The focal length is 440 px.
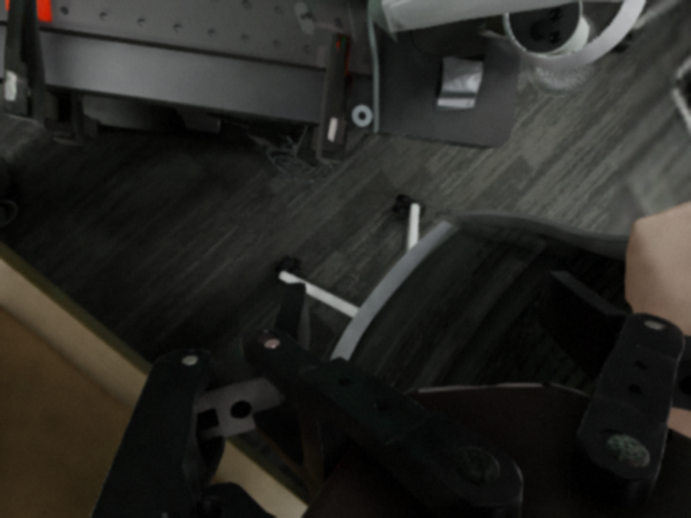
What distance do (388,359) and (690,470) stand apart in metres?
0.606

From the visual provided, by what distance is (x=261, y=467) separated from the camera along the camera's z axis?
1.565ft

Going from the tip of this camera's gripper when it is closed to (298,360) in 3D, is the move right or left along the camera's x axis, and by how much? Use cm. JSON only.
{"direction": "left", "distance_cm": 3.8}

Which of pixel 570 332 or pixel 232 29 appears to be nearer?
pixel 570 332

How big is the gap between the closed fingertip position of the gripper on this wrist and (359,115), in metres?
0.274

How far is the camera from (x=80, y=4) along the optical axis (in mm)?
322

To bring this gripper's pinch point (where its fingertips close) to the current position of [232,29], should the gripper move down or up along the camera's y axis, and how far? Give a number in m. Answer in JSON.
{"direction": "up", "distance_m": 0.193}

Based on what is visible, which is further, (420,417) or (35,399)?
(35,399)

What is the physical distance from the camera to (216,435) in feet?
0.362

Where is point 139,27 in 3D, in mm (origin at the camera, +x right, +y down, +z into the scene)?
(-156, -175, 334)

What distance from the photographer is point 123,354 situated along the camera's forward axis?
423 mm

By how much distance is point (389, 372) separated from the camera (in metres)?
0.655

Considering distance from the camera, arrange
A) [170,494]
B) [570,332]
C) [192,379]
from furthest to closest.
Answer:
[570,332] > [192,379] > [170,494]

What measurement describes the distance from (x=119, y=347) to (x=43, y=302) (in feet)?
0.250

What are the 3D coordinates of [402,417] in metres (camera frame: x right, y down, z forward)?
(0.010, 0.027, 0.074)

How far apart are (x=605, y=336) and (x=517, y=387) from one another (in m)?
0.044

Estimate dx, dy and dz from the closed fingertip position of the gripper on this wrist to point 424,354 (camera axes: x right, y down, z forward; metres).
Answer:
(0.084, 0.125, 0.454)

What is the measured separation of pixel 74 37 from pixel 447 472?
0.404m

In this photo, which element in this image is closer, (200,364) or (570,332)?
(200,364)

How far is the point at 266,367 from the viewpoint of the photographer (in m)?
0.096

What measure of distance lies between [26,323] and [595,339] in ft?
1.466

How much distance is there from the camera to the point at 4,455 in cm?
27.1

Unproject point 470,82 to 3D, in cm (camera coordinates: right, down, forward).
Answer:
(12.1, -17.1, 42.8)

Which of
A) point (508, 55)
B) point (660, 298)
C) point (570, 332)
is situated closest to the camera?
point (570, 332)

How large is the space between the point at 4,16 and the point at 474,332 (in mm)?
563

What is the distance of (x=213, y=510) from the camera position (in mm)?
73

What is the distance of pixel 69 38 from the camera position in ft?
1.099
